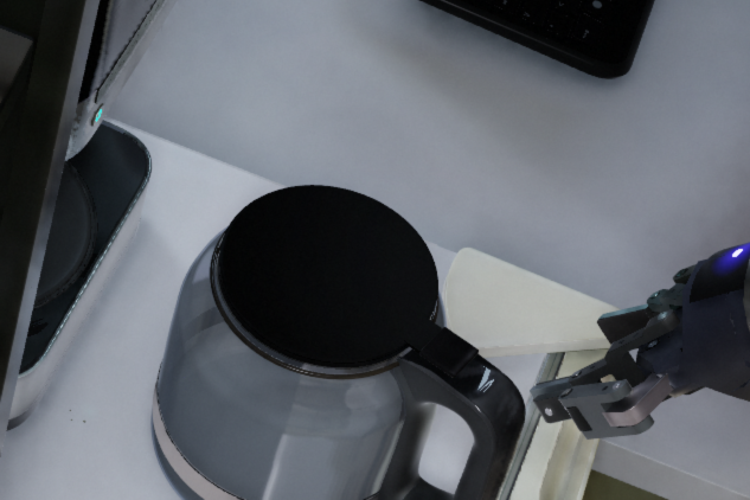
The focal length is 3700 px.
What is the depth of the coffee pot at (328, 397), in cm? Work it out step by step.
Actual size ~ 16.3 cm
Edges: (165, 342), (466, 342)
Size in the image = 466 - 165 = 301 px
Depth = focal length * actual size / size in the image = 3700 * 16.3 / 301 = 200.4 cm
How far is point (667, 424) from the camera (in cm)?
229.1
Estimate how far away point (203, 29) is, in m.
2.42
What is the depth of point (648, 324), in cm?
181.4
